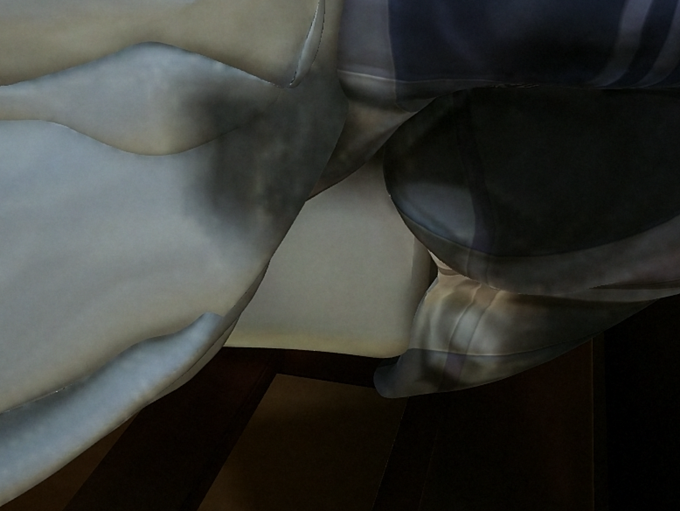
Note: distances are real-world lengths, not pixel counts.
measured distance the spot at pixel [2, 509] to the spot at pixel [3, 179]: 1.06 m
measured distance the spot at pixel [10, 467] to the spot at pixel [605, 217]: 0.17 m
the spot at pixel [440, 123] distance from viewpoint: 0.36 m
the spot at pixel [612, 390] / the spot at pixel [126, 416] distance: 0.41 m
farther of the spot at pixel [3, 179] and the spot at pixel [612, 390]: the spot at pixel [612, 390]
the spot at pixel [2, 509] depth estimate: 1.28 m
